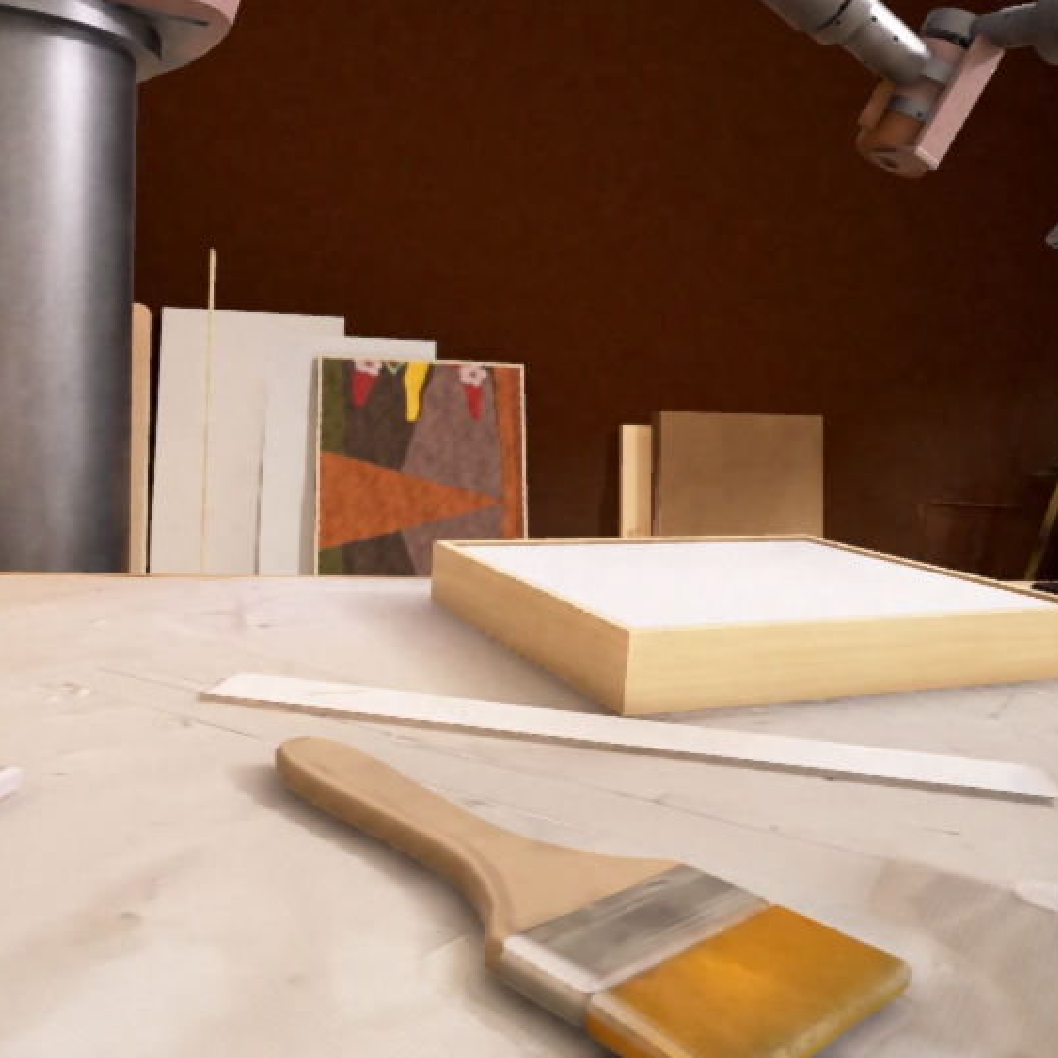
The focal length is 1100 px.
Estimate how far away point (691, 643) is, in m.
0.362
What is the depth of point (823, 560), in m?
0.525
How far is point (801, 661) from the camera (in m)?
0.380
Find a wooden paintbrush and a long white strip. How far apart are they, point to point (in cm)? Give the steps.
Wooden paintbrush: at (637, 944), depth ≈ 19.8 cm
Long white strip: at (1033, 782), depth ≈ 30.9 cm
Gap across the image ≈ 13.0 cm
Depth gap = 30.9 - 19.8 = 11.1 cm
Total distance = √(gap across the image² + depth gap²) = √(13.0² + 11.1²) = 17.1 cm
